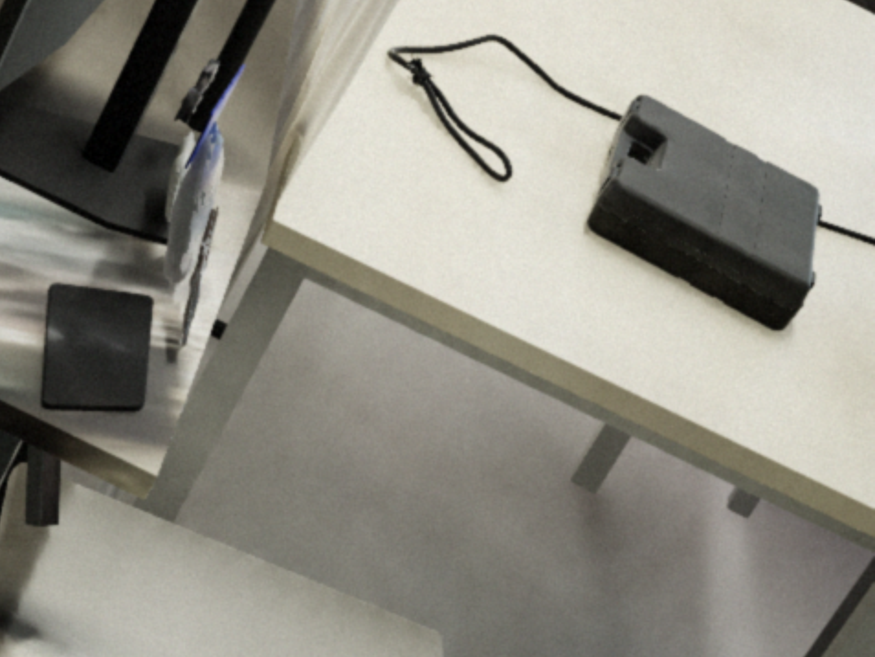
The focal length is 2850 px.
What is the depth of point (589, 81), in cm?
300.6
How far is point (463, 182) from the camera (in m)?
2.634
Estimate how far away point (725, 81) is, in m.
3.205
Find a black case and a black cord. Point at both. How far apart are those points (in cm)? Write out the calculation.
Black case: pixel (652, 213), depth ~ 264.8 cm
Black cord: pixel (431, 90), depth ~ 273.5 cm
Gap across the image ~ 23.6 cm
Depth gap = 273.5 - 264.8 = 8.7 cm
Distance = sqrt(gap across the image**2 + depth gap**2) = sqrt(23.6**2 + 8.7**2) = 25.2 cm
